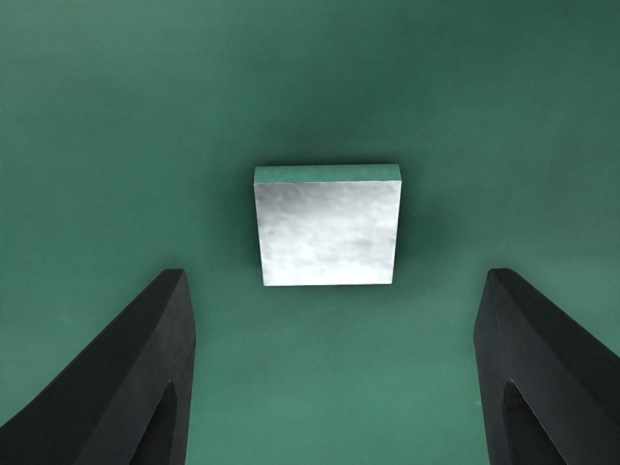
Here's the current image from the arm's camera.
How far must the jaws travel forward to reach the level of pixel (x=522, y=97)?
-> 1 cm.
Depth of the silver square block at pixel (x=295, y=236) from the viewer?
a: 5 cm b: 3 cm c: 9 cm
-> c
Is pixel (x=453, y=336) less than 1 cm from where the fingers end?
a: Yes b: No
-> b
